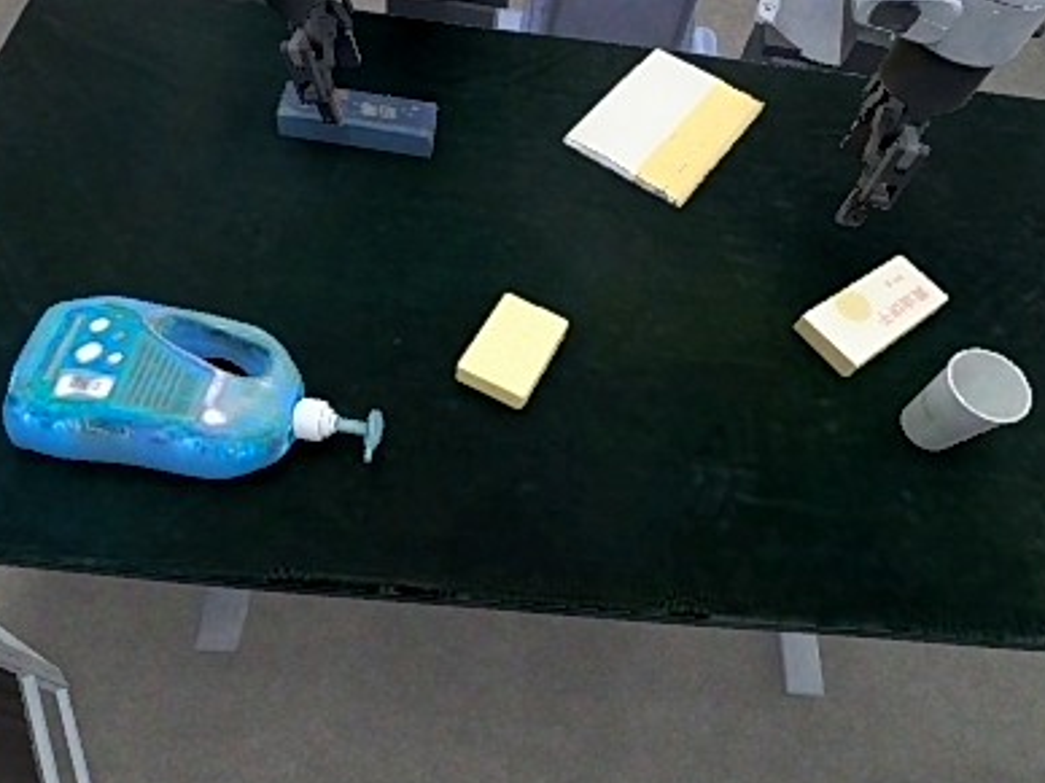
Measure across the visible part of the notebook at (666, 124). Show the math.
True span ≈ 15.1 cm
Endpoints: (611, 93), (721, 155)
Span in the image = √((721 − 611)² + (155 − 93)²) = 126 px
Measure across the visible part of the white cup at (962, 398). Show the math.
True span ≈ 7.1 cm
Endpoints: (949, 363), (976, 435)
Span in the image = √((976 − 949)² + (435 − 363)²) = 77 px
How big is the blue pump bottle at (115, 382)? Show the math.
True span ≈ 22.0 cm
Endpoints: (16, 363), (293, 416)
Span in the image = √((293 − 16)² + (416 − 363)²) = 282 px
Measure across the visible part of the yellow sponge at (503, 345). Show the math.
True span ≈ 6.9 cm
Endpoints: (479, 331), (543, 368)
Span in the image = √((543 − 479)² + (368 − 331)²) = 74 px
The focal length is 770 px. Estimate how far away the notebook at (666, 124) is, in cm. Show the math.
Depth = focal length × true span / span in the image = 770 × 15.1 / 126 = 92.3 cm
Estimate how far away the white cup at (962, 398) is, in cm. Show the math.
Depth = focal length × true span / span in the image = 770 × 7.1 / 77 = 71.0 cm
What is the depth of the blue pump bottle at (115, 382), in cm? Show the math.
Depth = focal length × true span / span in the image = 770 × 22.0 / 282 = 60.1 cm
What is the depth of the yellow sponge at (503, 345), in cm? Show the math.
Depth = focal length × true span / span in the image = 770 × 6.9 / 74 = 71.8 cm
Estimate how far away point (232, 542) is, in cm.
62.8
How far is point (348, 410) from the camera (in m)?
0.694
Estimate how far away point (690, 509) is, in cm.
68.1
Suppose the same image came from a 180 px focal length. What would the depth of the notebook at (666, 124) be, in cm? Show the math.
Depth = focal length × true span / span in the image = 180 × 15.1 / 126 = 21.6 cm
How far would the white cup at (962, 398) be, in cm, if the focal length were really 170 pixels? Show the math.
Depth = focal length × true span / span in the image = 170 × 7.1 / 77 = 15.7 cm
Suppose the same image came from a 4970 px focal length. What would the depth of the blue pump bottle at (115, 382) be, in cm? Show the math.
Depth = focal length × true span / span in the image = 4970 × 22.0 / 282 = 387.7 cm
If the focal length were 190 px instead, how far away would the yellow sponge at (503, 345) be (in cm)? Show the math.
Depth = focal length × true span / span in the image = 190 × 6.9 / 74 = 17.7 cm
